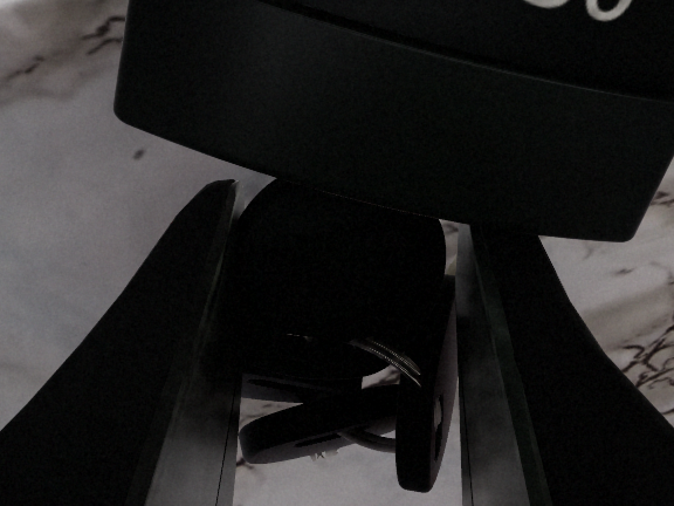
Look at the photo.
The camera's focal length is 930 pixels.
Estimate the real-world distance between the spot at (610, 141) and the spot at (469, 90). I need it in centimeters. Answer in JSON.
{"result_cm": 1.6}
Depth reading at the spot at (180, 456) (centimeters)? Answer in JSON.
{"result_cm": 8.1}
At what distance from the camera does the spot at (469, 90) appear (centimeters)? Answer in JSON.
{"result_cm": 8.6}
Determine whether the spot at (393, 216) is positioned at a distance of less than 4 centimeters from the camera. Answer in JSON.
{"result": false}
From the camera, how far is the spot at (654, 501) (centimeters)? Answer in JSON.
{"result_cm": 6.8}
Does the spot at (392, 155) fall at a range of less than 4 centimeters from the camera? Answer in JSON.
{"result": false}
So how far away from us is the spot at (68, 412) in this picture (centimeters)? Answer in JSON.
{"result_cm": 7.6}
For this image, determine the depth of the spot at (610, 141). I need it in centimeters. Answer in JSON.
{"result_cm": 9.1}
